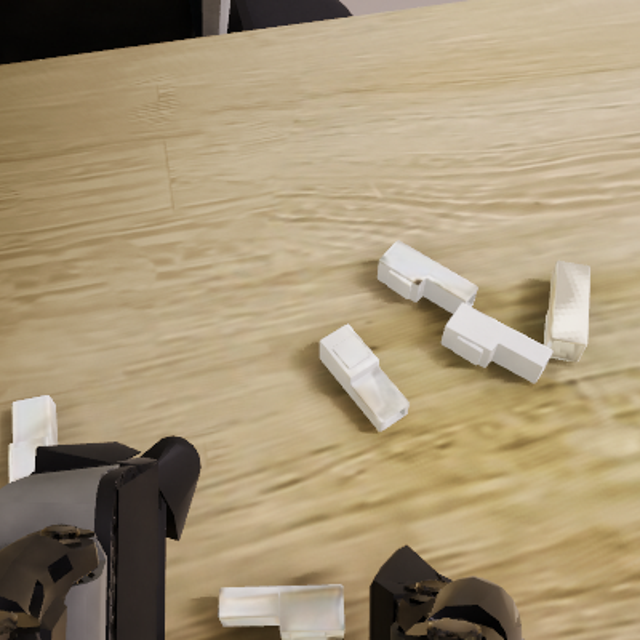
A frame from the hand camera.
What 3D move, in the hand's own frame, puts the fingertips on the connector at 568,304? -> 2.8 in to the right, 2.3 in up, 1.6 in forward
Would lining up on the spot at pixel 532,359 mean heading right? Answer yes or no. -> yes
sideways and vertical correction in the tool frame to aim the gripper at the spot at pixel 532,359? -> 2.3 in to the right, 1.8 in up
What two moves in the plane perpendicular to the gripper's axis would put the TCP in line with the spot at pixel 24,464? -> 2.3 in to the left, 0.9 in up
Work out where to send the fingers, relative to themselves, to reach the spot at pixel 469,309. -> 1.8 in to the right, 2.3 in up, 1.6 in forward
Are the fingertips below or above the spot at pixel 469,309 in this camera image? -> below
